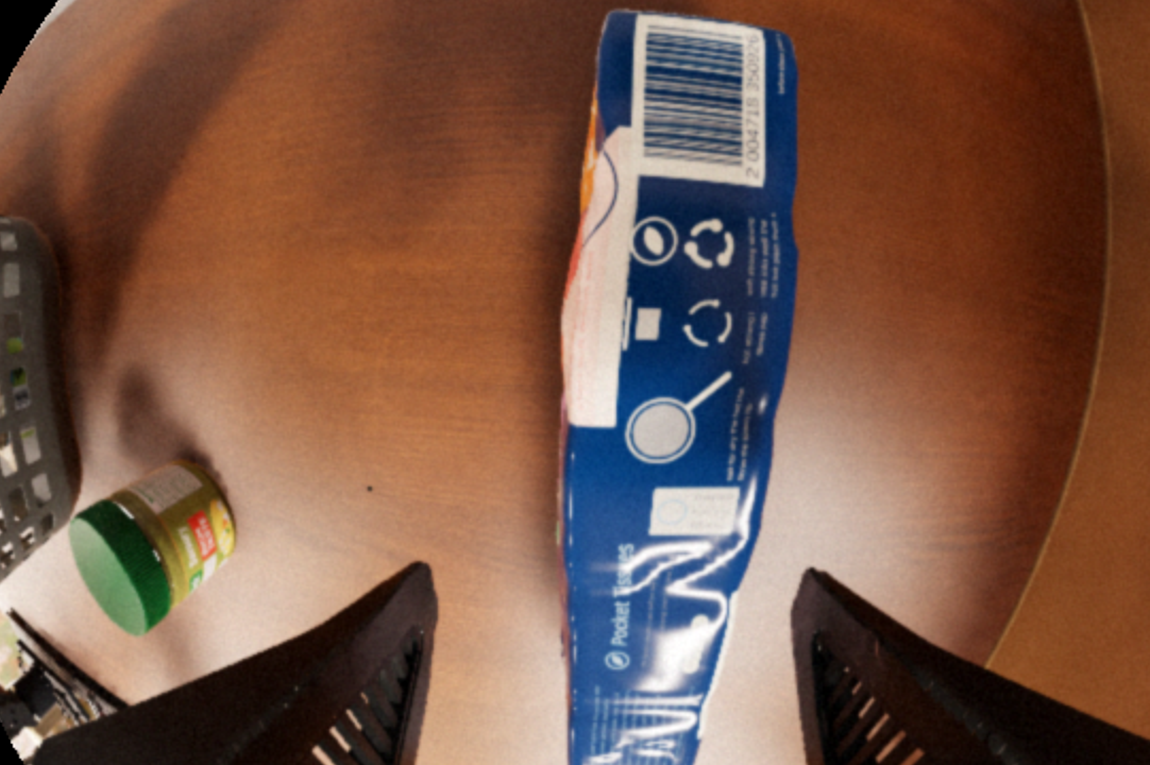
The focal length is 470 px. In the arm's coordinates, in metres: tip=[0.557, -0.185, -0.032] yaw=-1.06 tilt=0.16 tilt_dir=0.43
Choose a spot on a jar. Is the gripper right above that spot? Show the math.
Jar: pixel (196, 500)
Spot straight below the gripper: (616, 530)
Offset right in the image ≈ -0.209 m
Offset up in the image ≈ -0.037 m (as if seen from straight overhead; perspective puts the point's pixel above the landing spot)
Image right, in the arm's axes = (cos(yaw), sin(yaw)) = (cos(-1.06), sin(-1.06)) = (0.489, -0.872)
Image up, in the arm's axes = (-sin(yaw), cos(yaw)) = (0.872, 0.489)
Move = offset right × image right + offset up × image up = -0.209 × (0.489, -0.872) + (-0.037) × (0.872, 0.489) = (-0.134, 0.164) m
Goal = tip + move = (0.557, -0.185) + (-0.134, 0.164) = (0.423, -0.021) m
Length of the move = √((-0.134)² + 0.164²) = 0.212 m
Lined up (within 0.02 m)? 0.212 ≥ 0.02, so no
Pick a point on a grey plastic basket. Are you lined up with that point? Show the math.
Grey plastic basket: pixel (77, 455)
Spot straight below the gripper: (616, 530)
Offset right in the image ≈ -0.374 m
Offset up in the image ≈ -0.033 m (as if seen from straight overhead; perspective puts the point's pixel above the landing spot)
Image right, in the arm's axes = (cos(yaw), sin(yaw)) = (cos(-1.06), sin(-1.06)) = (0.489, -0.872)
Image up, in the arm's axes = (-sin(yaw), cos(yaw)) = (0.872, 0.489)
Move = offset right × image right + offset up × image up = -0.374 × (0.489, -0.872) + (-0.033) × (0.872, 0.489) = (-0.212, 0.310) m
Goal = tip + move = (0.557, -0.185) + (-0.212, 0.310) = (0.345, 0.125) m
Length of the move = √((-0.212)² + 0.310²) = 0.376 m
Lined up (within 0.02 m)? 0.376 ≥ 0.02, so no
